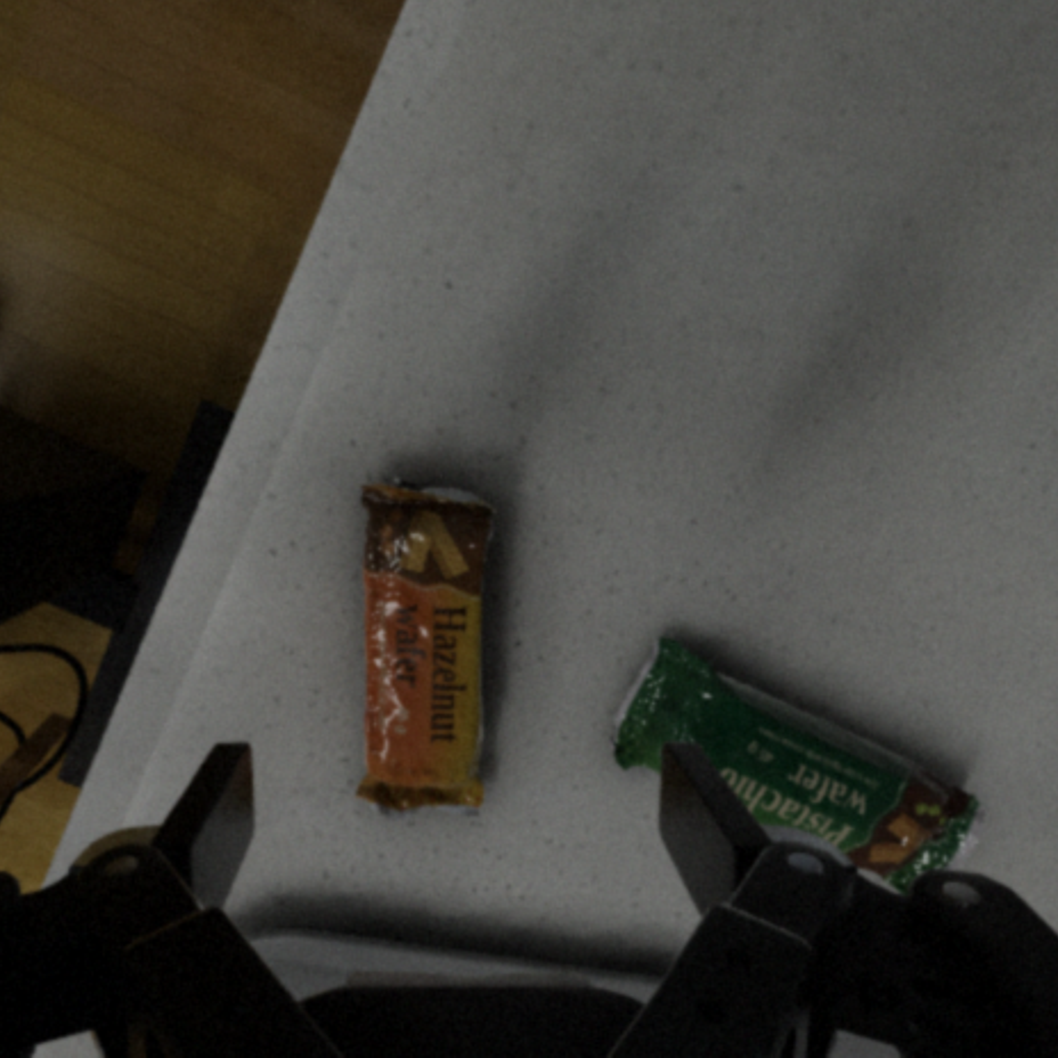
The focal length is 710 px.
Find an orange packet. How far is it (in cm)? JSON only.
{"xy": [441, 733], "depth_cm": 24.6}
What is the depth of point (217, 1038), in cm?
7.1
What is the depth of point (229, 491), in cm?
25.9
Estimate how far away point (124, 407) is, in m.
1.088
